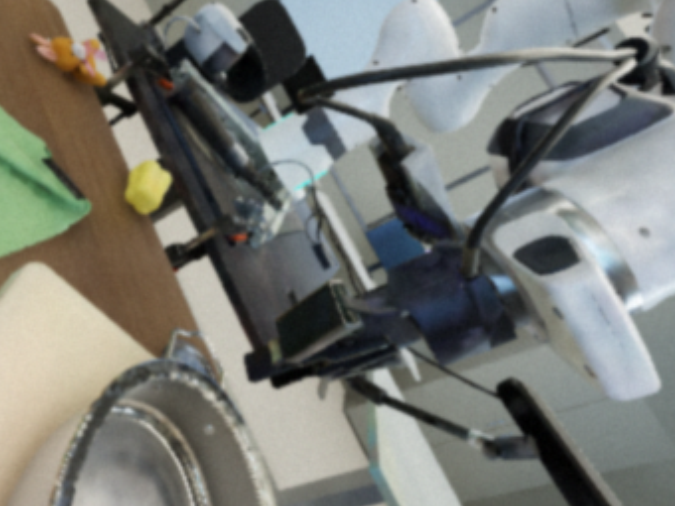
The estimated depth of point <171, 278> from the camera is 38.7cm.
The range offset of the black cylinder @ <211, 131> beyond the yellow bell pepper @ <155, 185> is 15.1cm.
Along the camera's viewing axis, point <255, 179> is 59.1cm out.
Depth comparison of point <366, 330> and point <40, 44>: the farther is point <40, 44>.
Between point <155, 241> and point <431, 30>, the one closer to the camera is point <155, 241>.
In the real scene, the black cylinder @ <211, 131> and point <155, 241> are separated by 21.8cm, point to point.
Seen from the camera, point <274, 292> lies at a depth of 60.4cm.
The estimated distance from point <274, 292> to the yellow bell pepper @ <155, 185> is 28.7cm.
